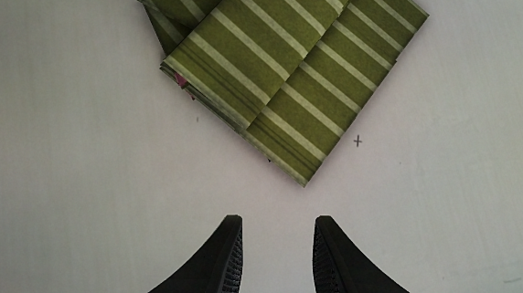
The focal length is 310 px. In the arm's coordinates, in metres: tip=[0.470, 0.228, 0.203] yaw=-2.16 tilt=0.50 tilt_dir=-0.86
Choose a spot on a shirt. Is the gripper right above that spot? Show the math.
Shirt: pixel (295, 22)
Spot straight below the gripper: (249, 211)
Error right in the image ≈ 0.031 m
Error up in the image ≈ 0.154 m
Image right, in the arm's axes = (cos(yaw), sin(yaw)) = (cos(-2.16), sin(-2.16)) = (-0.556, -0.831)
Image up, in the arm's axes = (-sin(yaw), cos(yaw)) = (0.831, -0.556)
Move = error right × image right + error up × image up = 0.031 × (-0.556, -0.831) + 0.154 × (0.831, -0.556) = (0.111, -0.111) m
Target = tip + move = (0.470, 0.228) + (0.111, -0.111) = (0.581, 0.117) m
Length of the move = √(0.111² + (-0.111)²) = 0.157 m
Lined up (within 0.02 m)? 0.157 ≥ 0.02, so no
